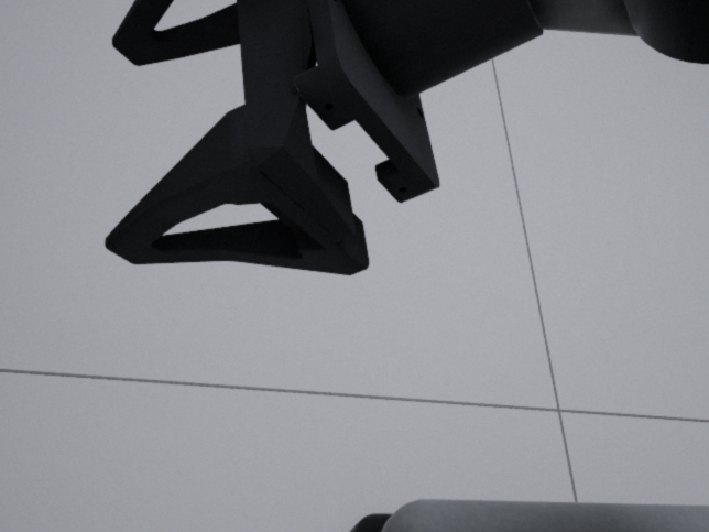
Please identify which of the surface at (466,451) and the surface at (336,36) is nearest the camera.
It looks like the surface at (336,36) is nearer.

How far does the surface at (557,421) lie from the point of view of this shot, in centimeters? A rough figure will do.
The surface at (557,421) sits about 98 cm away.

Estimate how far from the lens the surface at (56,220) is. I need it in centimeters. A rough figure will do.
The surface at (56,220) sits about 94 cm away.

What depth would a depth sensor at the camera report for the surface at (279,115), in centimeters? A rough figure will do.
20 cm from the camera.

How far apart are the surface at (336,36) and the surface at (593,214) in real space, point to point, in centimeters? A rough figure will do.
About 105 cm, straight-line.

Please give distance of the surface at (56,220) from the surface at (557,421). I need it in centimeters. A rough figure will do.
That's roughly 65 cm.

